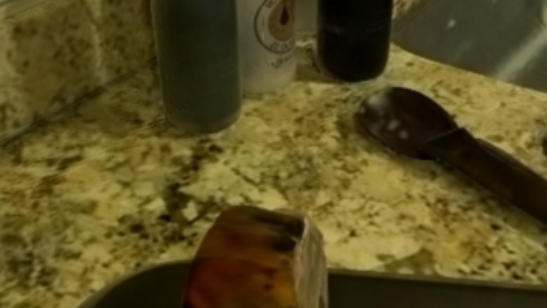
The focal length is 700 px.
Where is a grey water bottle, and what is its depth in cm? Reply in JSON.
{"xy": [193, 67], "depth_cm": 58.1}
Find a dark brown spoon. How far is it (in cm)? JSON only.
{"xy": [412, 125], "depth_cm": 60.0}
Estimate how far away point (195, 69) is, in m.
0.58
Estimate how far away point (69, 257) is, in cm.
49.8
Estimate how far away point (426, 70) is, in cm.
69.5
